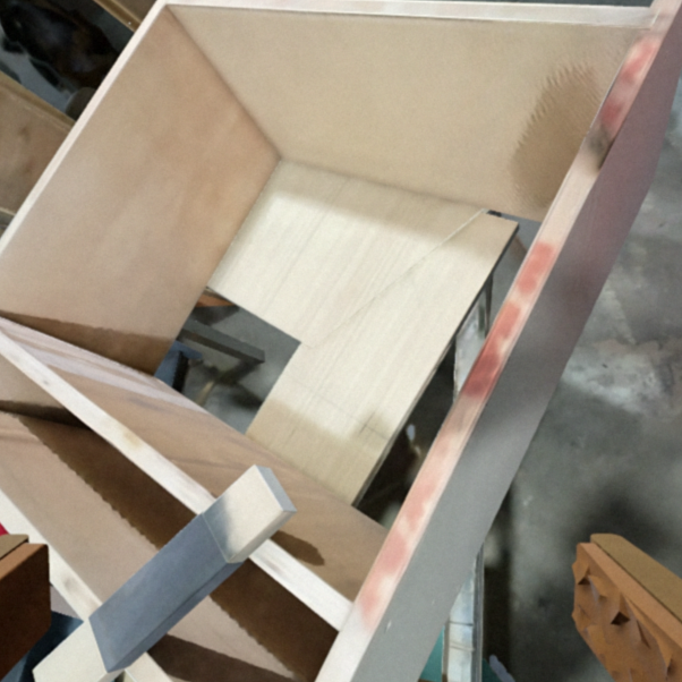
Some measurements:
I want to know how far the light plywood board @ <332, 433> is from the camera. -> 63.2 centimeters.
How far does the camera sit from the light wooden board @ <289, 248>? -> 75.3 centimeters.
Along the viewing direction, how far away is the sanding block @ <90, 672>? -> 31.3 centimeters.
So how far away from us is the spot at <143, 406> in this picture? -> 50.7 centimeters.
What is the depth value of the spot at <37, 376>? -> 45.1 centimeters.
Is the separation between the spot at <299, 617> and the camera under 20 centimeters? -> No.
